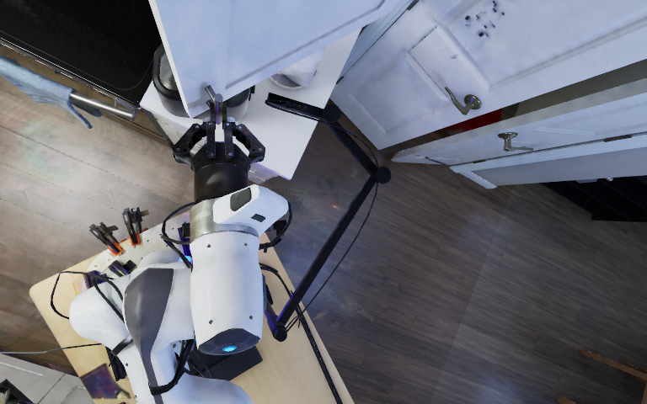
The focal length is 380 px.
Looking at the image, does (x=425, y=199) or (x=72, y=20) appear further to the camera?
(x=425, y=199)

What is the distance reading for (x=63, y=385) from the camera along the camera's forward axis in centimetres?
161.9

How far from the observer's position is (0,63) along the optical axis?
1038mm

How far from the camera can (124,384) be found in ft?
3.754

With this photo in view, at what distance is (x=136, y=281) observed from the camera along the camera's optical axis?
1.618 feet

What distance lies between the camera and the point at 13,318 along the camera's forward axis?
1.757 m

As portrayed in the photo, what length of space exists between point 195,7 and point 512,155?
189.0cm

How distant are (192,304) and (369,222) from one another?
1.852m

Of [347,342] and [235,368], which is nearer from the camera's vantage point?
[235,368]

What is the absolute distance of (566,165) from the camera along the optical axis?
1.755m

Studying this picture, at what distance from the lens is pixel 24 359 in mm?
1742

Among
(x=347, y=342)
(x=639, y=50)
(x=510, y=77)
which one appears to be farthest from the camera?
(x=347, y=342)

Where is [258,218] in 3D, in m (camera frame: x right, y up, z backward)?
(-0.082, -0.021, -0.475)

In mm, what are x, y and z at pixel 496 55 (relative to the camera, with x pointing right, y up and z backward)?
(511, 434, -1118)

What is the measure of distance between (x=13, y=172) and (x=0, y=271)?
462 millimetres

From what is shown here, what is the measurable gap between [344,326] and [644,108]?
1698 mm

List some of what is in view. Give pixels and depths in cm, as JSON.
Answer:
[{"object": "towel", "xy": [24, 76], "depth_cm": 105.3}, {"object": "door", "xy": [596, 124], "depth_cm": 120.7}]

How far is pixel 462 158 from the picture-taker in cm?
210.9
